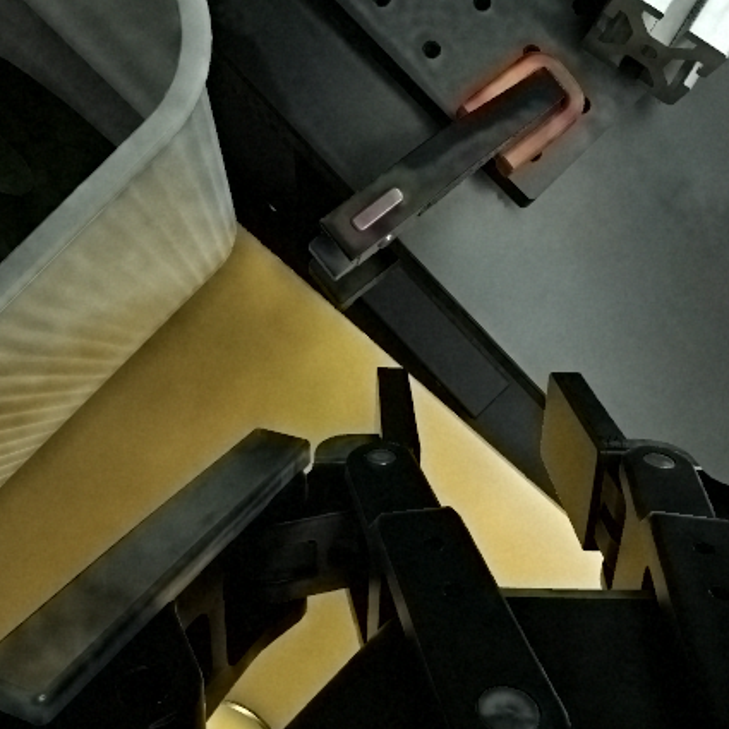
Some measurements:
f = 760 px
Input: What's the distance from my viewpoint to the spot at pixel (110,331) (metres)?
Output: ~0.227 metres.
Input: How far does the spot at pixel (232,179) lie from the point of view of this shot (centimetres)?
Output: ~103.8 centimetres.
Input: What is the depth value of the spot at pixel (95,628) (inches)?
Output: ~3.3 inches.
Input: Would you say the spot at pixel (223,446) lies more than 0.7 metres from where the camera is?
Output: Nope.
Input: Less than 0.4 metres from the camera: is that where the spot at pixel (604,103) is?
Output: Yep.
